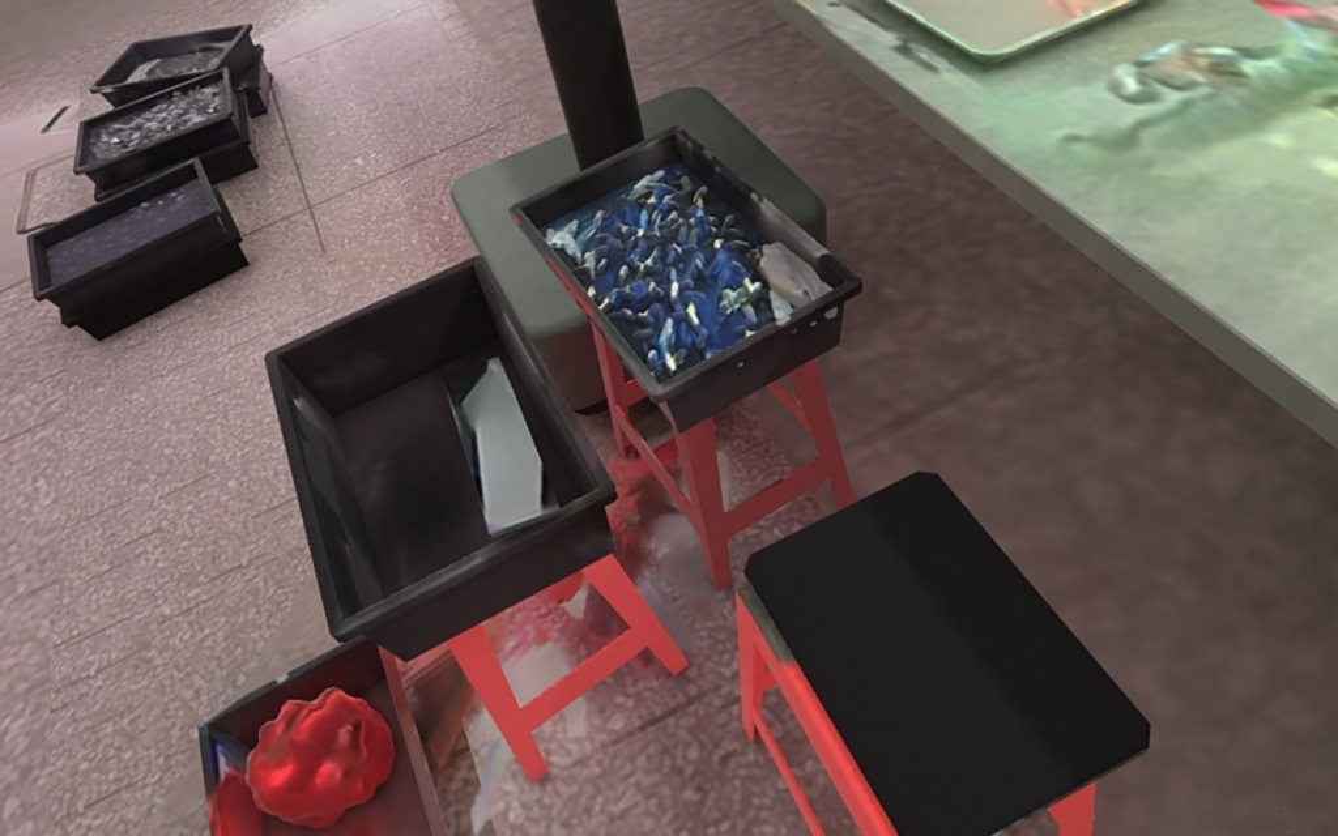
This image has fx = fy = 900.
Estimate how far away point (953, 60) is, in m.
0.919
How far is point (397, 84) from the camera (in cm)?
272.7
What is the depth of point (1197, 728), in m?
1.146
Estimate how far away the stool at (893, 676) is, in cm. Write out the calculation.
True size: about 32.9 cm
Edge pixels: (778, 540), (1019, 824)
Size in the image = sqrt((1019 - 778)^2 + (824 - 540)^2) = 372 px
Depth = focal length * true size / size in the image = 900 * 32.9 / 372 = 79.6 cm
